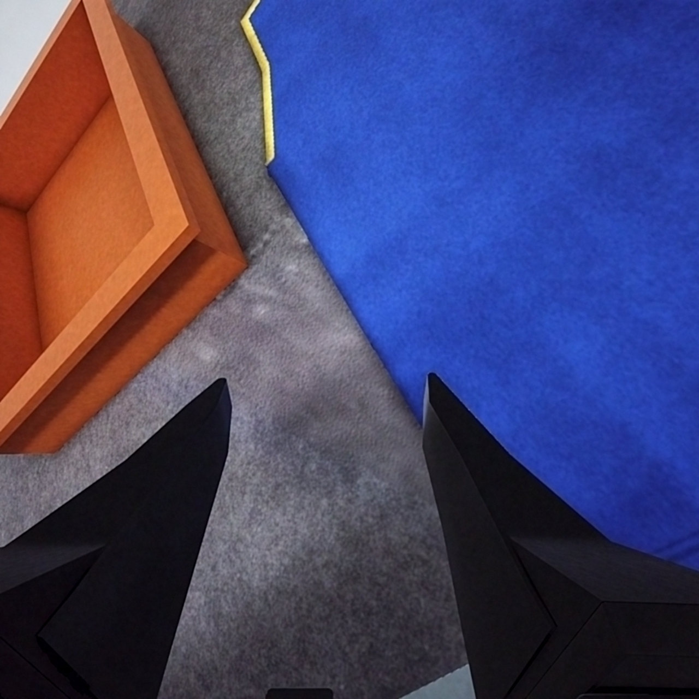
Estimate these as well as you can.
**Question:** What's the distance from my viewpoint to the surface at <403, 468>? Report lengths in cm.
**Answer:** roughly 19.7 centimeters

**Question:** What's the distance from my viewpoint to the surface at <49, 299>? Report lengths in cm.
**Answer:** roughly 41.9 centimeters

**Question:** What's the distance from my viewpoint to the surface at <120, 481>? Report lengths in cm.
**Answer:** roughly 7.9 centimeters

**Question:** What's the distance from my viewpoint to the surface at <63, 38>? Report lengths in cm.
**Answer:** roughly 38.4 centimeters

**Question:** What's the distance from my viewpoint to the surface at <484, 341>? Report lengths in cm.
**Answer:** roughly 18.3 centimeters

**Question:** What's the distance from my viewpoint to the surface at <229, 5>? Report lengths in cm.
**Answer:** roughly 35.6 centimeters

